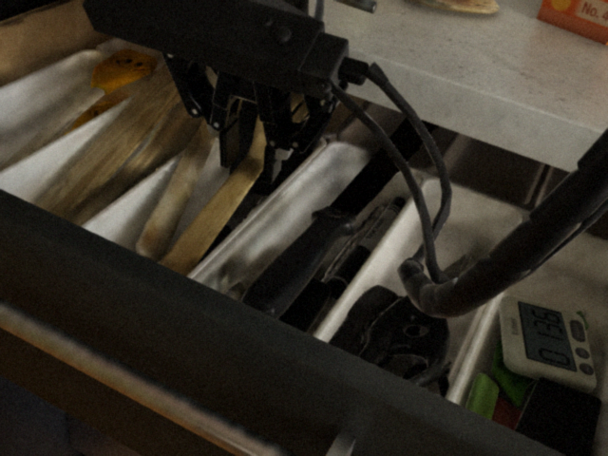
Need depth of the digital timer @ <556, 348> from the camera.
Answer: 0.498 m
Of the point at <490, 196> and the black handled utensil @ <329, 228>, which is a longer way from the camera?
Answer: The point at <490, 196>
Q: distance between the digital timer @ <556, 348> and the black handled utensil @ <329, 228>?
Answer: 0.185 m
